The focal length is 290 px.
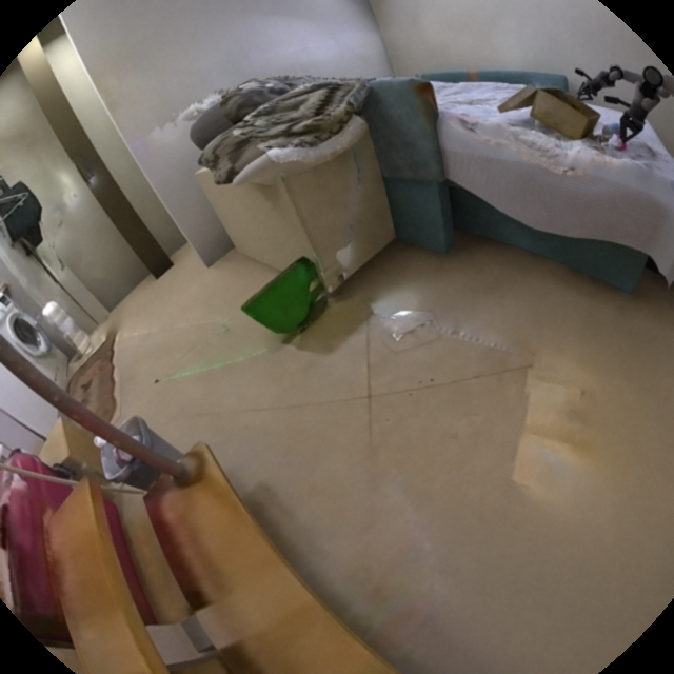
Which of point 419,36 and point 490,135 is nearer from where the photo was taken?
point 490,135

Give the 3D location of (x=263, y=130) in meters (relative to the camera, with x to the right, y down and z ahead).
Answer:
(-0.207, -0.586, 0.671)

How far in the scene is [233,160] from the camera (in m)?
0.711

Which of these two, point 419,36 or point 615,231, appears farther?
point 419,36

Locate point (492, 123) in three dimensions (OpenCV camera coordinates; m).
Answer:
(0.428, -0.587, 0.579)

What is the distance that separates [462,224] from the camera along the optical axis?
1052 mm

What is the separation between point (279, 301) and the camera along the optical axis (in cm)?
94.6

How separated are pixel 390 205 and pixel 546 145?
2.068 ft

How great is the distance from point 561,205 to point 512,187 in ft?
0.473

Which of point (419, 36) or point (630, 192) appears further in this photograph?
point (419, 36)

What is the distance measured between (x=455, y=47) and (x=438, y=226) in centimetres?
184.4

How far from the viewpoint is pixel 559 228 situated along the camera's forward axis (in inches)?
23.40

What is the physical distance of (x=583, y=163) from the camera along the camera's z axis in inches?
17.84

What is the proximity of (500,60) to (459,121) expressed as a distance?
5.222 ft

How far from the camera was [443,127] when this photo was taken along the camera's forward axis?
65.8 cm

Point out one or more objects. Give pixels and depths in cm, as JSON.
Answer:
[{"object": "patterned throw", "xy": [312, 98], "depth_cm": 67.2}, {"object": "green dustpan", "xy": [301, 300], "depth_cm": 100.9}, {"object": "brown cardboard box", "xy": [558, 112], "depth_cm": 50.8}]

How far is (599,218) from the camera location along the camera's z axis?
48.8cm

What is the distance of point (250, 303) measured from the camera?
87.2cm
